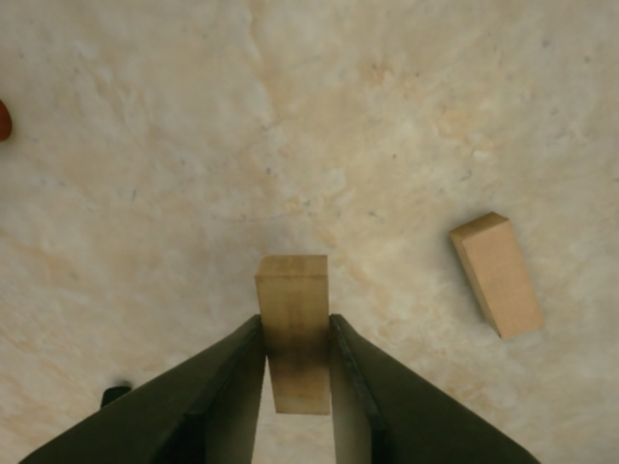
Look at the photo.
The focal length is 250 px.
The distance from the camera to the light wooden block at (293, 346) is 10 cm.
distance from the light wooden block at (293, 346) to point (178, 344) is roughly 14 cm
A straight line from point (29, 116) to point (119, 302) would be 13 cm long.
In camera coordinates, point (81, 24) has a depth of 12 cm.
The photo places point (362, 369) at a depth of 6 cm.
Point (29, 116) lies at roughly 14 cm from the camera.
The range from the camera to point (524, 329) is 15 cm.
